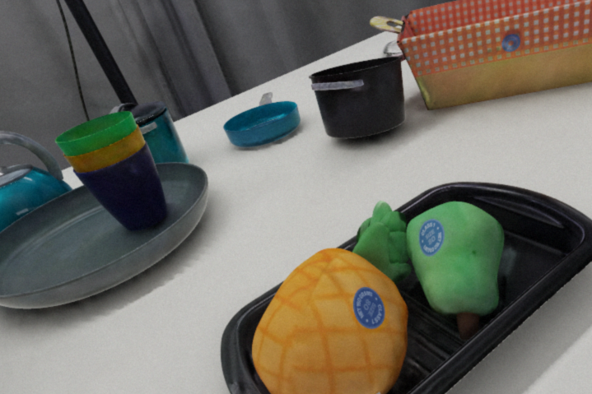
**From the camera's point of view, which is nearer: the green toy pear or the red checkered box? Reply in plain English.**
Of the green toy pear and the red checkered box, the one in front from the camera's view is the green toy pear.

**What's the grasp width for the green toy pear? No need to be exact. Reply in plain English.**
The width across the green toy pear works out to 6 cm.

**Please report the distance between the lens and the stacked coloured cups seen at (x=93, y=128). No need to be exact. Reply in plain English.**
From where the picture was taken, the stacked coloured cups seen at (x=93, y=128) is about 51 cm away.

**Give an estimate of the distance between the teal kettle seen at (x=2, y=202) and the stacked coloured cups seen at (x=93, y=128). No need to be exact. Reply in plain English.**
The teal kettle seen at (x=2, y=202) and the stacked coloured cups seen at (x=93, y=128) are 16 cm apart.

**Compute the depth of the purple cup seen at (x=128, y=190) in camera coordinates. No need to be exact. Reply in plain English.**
From the lens, the purple cup seen at (x=128, y=190) is about 49 cm away.

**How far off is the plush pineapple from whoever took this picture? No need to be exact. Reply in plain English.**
The estimated depth of the plush pineapple from the camera is 23 cm.

